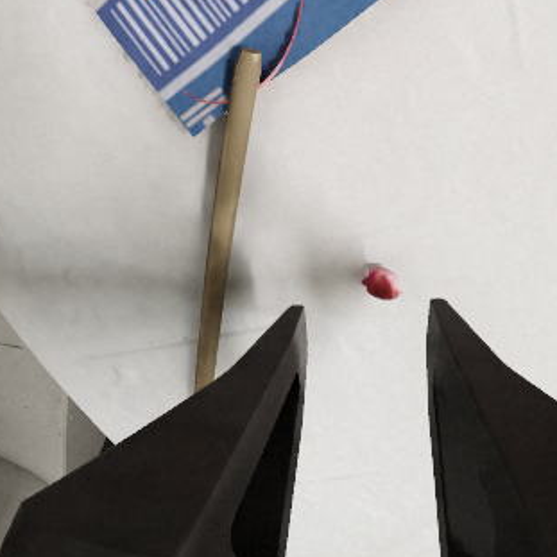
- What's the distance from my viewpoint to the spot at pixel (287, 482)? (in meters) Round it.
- approximately 0.10 m
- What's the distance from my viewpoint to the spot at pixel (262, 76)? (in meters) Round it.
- approximately 0.10 m
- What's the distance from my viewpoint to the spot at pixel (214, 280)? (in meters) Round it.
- approximately 0.13 m
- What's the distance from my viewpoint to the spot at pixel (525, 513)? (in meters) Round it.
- approximately 0.05 m
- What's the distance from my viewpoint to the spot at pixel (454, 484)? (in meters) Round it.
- approximately 0.09 m
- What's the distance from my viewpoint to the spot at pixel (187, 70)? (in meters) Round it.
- approximately 0.10 m
